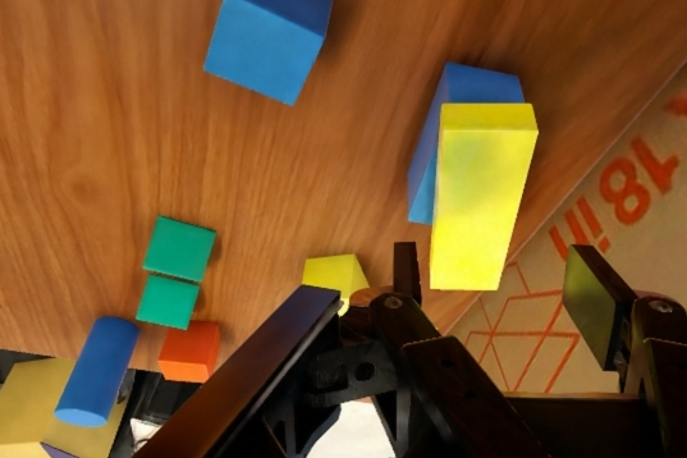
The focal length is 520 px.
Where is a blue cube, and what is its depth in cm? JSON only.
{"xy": [266, 62], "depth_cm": 15.9}
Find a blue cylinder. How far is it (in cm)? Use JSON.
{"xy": [91, 376], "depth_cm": 31.4}
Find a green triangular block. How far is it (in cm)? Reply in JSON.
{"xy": [189, 251], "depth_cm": 26.6}
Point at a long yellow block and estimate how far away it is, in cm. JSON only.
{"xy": [477, 205], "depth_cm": 18.4}
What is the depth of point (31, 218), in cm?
26.7
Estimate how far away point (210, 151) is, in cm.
22.9
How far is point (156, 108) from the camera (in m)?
0.211
